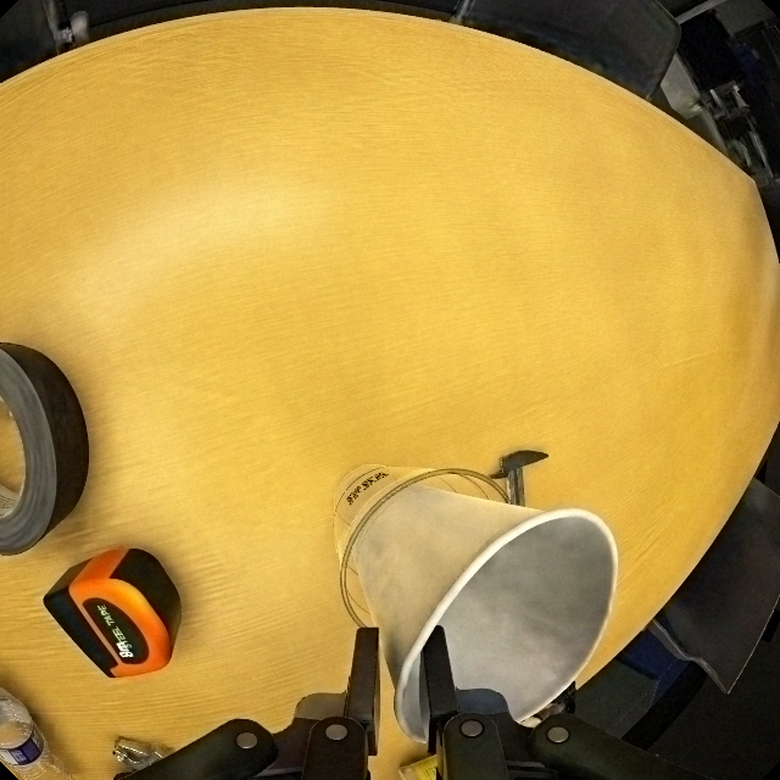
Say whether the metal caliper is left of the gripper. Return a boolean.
False
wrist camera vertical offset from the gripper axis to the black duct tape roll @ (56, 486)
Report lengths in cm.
2.9 up
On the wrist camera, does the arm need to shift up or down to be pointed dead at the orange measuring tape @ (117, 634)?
down
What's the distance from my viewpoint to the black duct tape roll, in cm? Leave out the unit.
13.7
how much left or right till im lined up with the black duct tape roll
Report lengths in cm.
18.1 left
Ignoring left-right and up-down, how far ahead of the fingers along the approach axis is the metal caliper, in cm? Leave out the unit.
19.3
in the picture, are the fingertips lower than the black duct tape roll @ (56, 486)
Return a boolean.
True
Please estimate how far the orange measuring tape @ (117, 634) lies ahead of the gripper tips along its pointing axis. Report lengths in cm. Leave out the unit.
4.3
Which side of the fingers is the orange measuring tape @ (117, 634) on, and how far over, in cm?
16.6 left
